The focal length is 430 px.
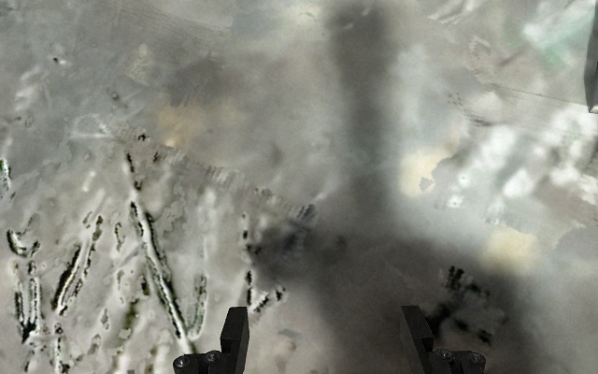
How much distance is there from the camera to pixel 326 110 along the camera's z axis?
282mm

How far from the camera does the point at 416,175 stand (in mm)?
261

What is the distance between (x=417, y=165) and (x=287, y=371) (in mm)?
142

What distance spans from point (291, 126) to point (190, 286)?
4.67 inches

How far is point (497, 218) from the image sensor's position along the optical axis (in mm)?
246

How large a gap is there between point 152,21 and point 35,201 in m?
0.15

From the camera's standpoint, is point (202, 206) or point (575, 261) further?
point (202, 206)

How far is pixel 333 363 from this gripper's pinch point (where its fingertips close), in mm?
72

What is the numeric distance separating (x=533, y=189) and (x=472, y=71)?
0.08 meters

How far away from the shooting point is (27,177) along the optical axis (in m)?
0.30

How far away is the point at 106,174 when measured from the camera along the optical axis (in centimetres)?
29.2

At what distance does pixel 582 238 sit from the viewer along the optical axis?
0.24 metres

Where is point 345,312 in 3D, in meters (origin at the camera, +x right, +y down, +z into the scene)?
(0.026, 0.071, 0.243)

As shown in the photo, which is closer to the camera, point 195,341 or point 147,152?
point 195,341

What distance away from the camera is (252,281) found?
0.26 m

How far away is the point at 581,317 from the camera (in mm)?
225

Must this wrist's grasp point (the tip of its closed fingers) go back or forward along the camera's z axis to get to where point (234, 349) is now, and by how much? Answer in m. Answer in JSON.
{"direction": "back", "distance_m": 0.024}

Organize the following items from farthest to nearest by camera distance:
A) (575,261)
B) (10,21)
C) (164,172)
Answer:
(10,21) > (164,172) > (575,261)

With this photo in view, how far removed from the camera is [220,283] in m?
0.26

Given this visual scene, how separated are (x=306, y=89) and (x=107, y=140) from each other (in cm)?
14.3

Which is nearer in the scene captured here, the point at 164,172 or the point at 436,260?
the point at 436,260

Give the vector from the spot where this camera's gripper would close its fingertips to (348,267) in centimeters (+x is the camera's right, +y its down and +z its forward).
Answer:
(1.8, -1.0, 7.3)

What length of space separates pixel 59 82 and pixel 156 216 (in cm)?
13.7

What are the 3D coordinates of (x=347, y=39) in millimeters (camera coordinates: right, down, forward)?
(33, -101, 296)

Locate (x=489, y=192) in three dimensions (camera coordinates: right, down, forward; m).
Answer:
(0.111, 0.003, 0.251)

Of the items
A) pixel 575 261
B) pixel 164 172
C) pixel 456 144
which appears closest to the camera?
pixel 575 261

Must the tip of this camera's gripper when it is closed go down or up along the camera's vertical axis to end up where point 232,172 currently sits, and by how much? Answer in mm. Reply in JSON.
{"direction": "up", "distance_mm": 66}
